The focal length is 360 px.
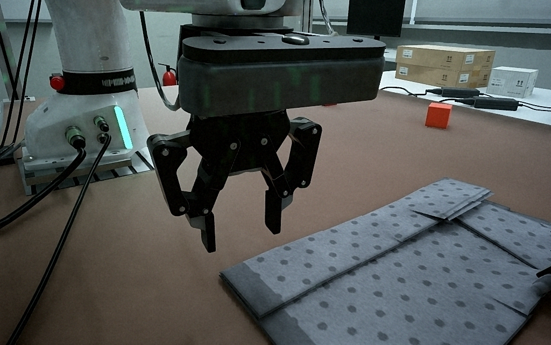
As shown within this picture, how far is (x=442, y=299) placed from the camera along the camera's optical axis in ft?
1.120

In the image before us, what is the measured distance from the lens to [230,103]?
6.80 inches

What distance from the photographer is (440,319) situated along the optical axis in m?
0.319

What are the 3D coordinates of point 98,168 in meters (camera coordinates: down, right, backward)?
(-0.007, -0.289, -0.581)

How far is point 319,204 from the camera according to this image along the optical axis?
52.3cm

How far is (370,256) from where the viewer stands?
0.395 meters

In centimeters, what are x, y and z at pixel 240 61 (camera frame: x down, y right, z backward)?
(-5.2, -1.6, -16.5)

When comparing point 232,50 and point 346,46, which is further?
point 346,46

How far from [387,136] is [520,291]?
53.3 centimetres

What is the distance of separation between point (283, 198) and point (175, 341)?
0.495ft

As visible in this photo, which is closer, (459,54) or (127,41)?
(127,41)

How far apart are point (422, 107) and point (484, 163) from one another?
0.474 m

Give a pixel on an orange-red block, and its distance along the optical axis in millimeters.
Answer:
(436, 118), 897 millimeters

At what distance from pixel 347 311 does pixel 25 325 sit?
0.910 ft

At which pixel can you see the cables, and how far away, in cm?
(64, 236), 39.0 cm

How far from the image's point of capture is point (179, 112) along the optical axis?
39.40 inches

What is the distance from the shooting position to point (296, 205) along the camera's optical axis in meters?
0.521

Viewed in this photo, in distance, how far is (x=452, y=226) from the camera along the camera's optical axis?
46.5cm
